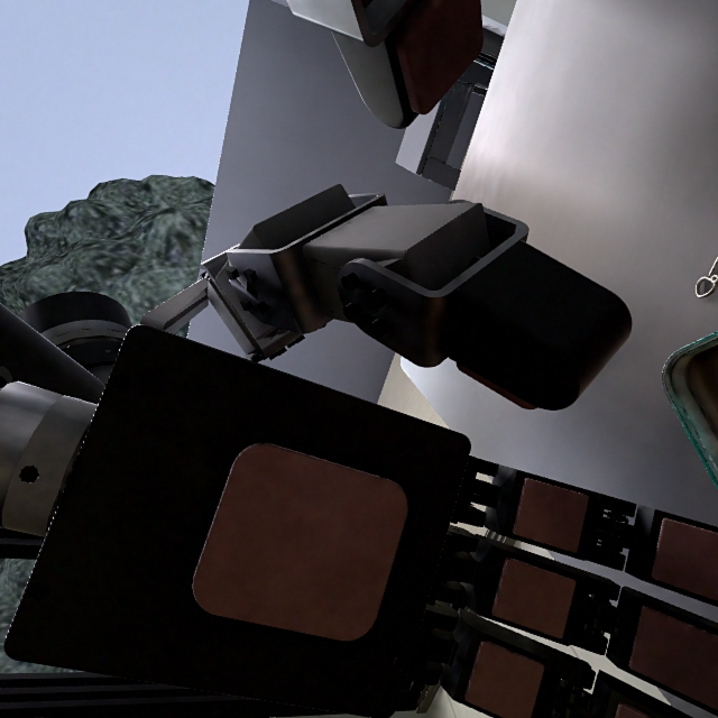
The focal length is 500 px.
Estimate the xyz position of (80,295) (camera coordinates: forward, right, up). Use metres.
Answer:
(0.435, -0.242, 0.055)

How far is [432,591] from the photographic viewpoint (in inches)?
7.77

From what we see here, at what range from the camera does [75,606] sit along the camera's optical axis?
15.3 centimetres

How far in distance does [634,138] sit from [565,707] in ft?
1.249

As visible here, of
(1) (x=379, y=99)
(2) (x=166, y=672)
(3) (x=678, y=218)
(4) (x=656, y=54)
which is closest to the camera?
(1) (x=379, y=99)

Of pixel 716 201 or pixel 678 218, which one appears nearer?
pixel 716 201

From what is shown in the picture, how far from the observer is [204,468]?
0.544ft

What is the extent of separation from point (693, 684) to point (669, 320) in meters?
0.221

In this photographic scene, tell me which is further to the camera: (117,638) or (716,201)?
(716,201)

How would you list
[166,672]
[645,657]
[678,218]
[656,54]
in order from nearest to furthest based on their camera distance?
1. [166,672]
2. [645,657]
3. [678,218]
4. [656,54]

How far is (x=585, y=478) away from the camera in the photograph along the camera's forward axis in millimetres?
370

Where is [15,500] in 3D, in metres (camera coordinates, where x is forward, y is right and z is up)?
(0.148, -0.102, -0.042)

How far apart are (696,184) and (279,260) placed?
32.7cm

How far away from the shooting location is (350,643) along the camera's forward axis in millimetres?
178

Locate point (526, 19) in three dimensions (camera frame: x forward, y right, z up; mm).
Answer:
(567, 190, 384)

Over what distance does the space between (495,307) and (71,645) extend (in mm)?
160

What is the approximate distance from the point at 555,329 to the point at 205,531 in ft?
0.425

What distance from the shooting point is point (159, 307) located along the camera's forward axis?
18.3cm

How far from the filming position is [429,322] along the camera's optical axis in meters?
0.098

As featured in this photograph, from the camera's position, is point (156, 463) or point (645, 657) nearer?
point (156, 463)

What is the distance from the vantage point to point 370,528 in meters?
0.178

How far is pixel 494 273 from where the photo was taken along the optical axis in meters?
0.099

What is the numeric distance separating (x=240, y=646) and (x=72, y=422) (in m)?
0.092
